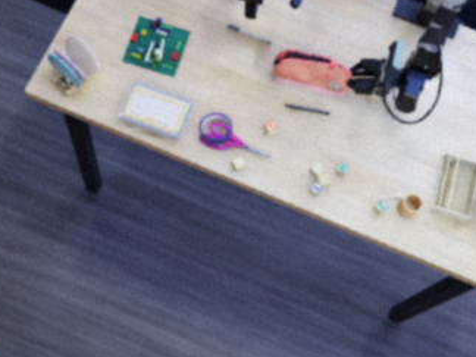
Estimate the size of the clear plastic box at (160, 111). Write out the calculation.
Actual span ≈ 19.2 cm
Endpoints: (123, 97), (187, 121)
Apparent span = √((187 − 123)² + (121 − 97)²) = 68 px
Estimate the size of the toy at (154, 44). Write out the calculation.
Actual span ≈ 15.3 cm
Endpoints: (132, 36), (181, 54)
Apparent span = √((181 − 132)² + (54 − 36)²) = 52 px
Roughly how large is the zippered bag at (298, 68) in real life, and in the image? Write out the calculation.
Actual span ≈ 21.8 cm
Endpoints: (273, 62), (346, 80)
Apparent span = √((346 − 273)² + (80 − 62)²) = 75 px
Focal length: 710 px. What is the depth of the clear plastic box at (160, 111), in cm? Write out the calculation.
Depth = focal length × actual span / apparent span = 710 × 19.2 / 68 = 200.5 cm
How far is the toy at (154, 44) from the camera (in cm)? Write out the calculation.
Depth = focal length × actual span / apparent span = 710 × 15.3 / 52 = 208.9 cm
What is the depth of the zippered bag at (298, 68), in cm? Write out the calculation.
Depth = focal length × actual span / apparent span = 710 × 21.8 / 75 = 206.4 cm
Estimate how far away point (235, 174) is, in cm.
199.5
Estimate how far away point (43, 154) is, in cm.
292.5
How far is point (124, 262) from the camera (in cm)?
281.3
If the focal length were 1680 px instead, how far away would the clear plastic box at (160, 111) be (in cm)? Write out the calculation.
Depth = focal length × actual span / apparent span = 1680 × 19.2 / 68 = 474.4 cm
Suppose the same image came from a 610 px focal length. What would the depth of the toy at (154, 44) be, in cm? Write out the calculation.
Depth = focal length × actual span / apparent span = 610 × 15.3 / 52 = 179.5 cm
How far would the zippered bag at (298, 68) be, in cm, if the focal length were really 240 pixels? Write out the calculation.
Depth = focal length × actual span / apparent span = 240 × 21.8 / 75 = 69.8 cm
